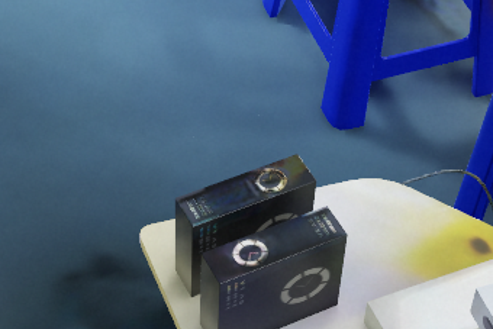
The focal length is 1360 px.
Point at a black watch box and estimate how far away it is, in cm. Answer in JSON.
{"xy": [268, 277], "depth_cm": 142.7}
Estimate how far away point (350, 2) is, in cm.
237.2
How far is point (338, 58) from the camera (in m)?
2.453
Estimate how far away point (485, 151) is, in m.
2.086
